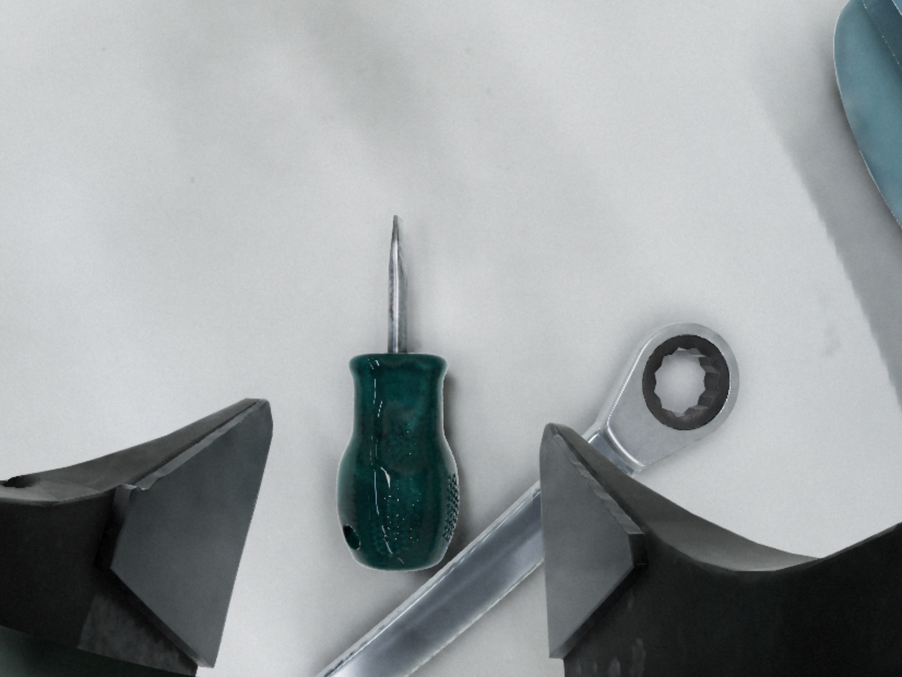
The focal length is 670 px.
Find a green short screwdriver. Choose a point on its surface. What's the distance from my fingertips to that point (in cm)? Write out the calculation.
Where the fingertips would meet: at (406, 404), depth ≈ 14.4 cm
Green short screwdriver: at (404, 517), depth ≈ 16.7 cm
Ahead = object depth - fingertip depth = 16.7 - 14.4 = 2.3 cm
Right of the fingertips ≈ -0.2 cm
Down from the fingertips ≈ 3.3 cm
Straight-line distance = sqrt(ahead^2 + right^2 + down^2) = sqrt(2.3^2 + (-0.2)^2 + 3.3^2) = 4.0 cm
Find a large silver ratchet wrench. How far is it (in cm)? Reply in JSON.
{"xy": [443, 596], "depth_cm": 18.9}
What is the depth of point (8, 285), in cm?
20.5
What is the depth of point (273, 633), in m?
0.20
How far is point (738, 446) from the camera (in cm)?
20.0
